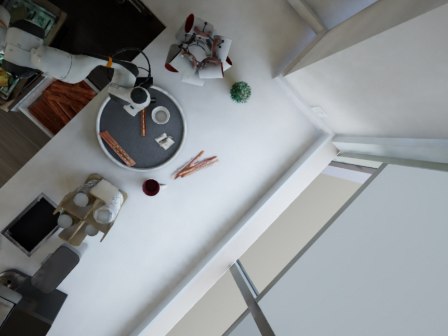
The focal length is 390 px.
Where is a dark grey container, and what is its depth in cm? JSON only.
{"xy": [69, 258], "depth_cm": 181.5}
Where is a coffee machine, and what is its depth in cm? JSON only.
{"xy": [26, 307], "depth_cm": 173.3}
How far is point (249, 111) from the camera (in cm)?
213.0
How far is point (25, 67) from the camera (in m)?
1.426
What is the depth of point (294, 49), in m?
2.142
